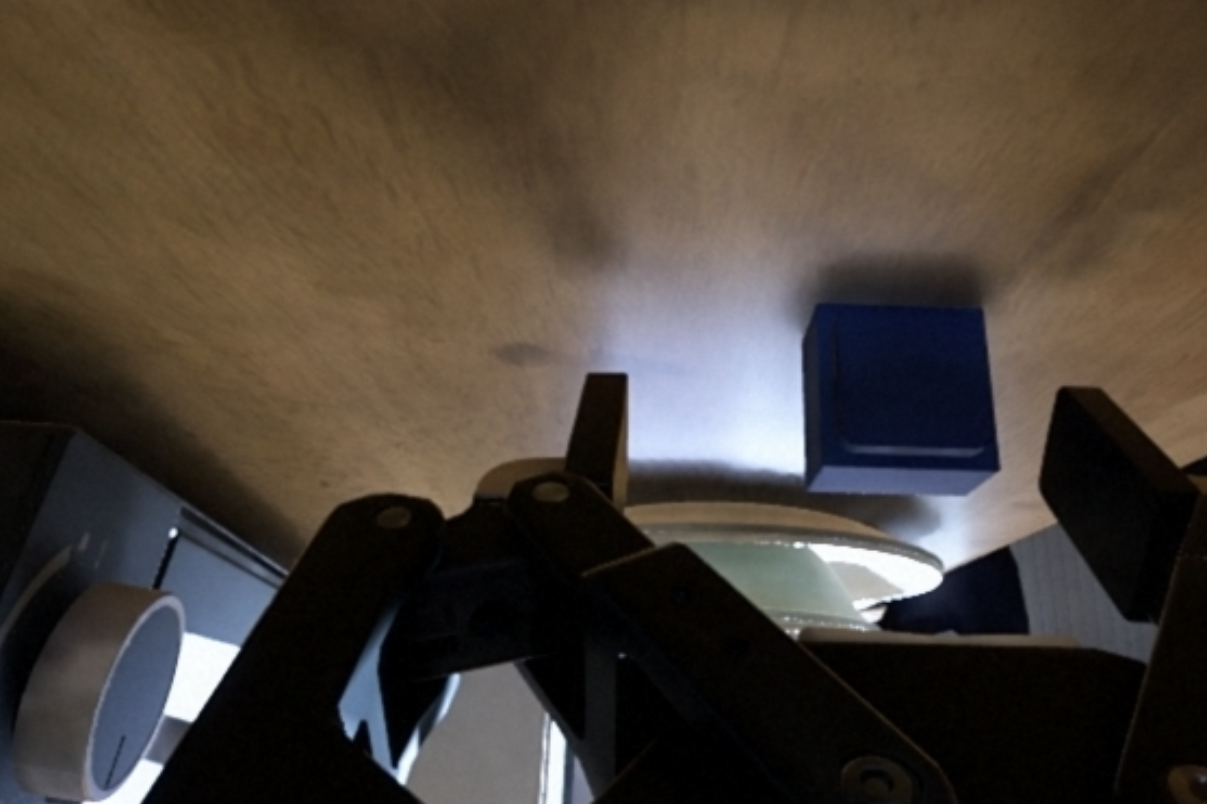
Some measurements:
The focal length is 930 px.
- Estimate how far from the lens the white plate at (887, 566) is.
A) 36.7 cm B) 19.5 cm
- A)
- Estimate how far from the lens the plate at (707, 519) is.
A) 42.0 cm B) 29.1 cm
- B)
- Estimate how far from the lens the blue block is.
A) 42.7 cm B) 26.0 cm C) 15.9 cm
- C)
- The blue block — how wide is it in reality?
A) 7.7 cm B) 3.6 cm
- B)
